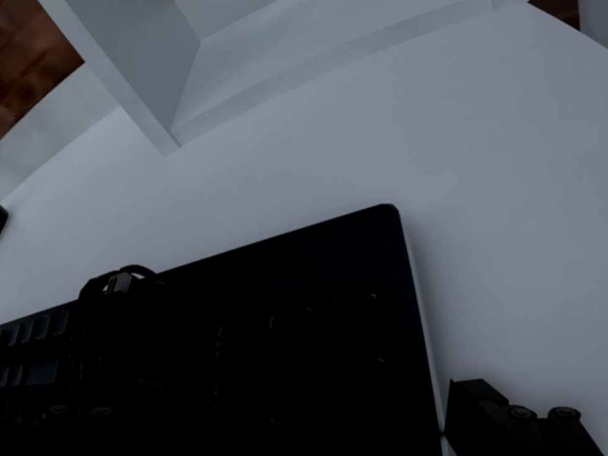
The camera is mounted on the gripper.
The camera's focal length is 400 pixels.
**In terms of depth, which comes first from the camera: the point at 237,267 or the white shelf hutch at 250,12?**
The closer one is the point at 237,267.

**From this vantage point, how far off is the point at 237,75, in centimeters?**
Depth: 29.6 cm.

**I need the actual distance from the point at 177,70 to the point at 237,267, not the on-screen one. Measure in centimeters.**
Around 27.3 cm.

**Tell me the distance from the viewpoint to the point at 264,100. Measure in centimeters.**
It's about 27.8 cm away.

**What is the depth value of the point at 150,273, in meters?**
It's roughly 0.171 m from the lens.

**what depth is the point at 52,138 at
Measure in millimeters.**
502 mm from the camera.

